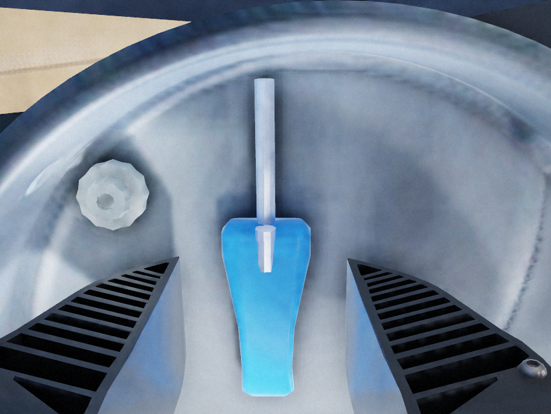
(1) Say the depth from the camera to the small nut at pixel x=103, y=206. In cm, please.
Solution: The picture puts the small nut at pixel x=103, y=206 at a depth of 13.5 centimetres.
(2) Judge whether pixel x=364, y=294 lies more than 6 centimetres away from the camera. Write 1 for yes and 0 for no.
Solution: 1
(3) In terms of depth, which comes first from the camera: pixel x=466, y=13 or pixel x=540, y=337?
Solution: Comparing pixel x=466, y=13 with pixel x=540, y=337, the nearer to the camera is pixel x=540, y=337.
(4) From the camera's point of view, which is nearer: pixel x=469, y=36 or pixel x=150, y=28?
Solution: In the depth comparison of pixel x=469, y=36 and pixel x=150, y=28, the closer one is pixel x=469, y=36.
